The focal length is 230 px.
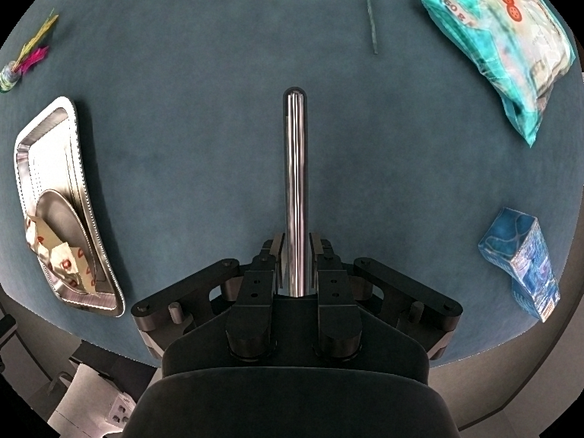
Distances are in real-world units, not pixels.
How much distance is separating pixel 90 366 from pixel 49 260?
0.374m

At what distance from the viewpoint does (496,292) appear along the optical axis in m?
0.197

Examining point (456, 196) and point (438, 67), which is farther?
point (456, 196)

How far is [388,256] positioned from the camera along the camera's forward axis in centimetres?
18.3

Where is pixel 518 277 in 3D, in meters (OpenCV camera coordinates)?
(0.206, 0.054, 0.135)

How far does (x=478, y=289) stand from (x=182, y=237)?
31.0 cm

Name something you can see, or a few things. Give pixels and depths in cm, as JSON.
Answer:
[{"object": "silver wrapper", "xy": [71, 271], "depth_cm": 14.7}, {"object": "blue box", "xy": [515, 247], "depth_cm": 13.2}, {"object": "stick", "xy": [299, 133], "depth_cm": 12.6}]

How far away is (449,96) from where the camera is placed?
0.457 feet

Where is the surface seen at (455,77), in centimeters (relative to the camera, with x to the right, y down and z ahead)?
(13.5, -11.7, 13.3)

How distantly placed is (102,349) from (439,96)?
0.708m

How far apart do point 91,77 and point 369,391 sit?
0.936 feet

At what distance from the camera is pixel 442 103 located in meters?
0.142

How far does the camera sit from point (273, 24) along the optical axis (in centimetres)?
12.9

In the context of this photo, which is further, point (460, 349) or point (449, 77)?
point (460, 349)

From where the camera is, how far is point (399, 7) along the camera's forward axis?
0.118m

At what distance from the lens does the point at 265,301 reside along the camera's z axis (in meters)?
0.074

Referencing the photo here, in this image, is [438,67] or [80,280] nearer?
[438,67]

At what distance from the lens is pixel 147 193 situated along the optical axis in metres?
0.172
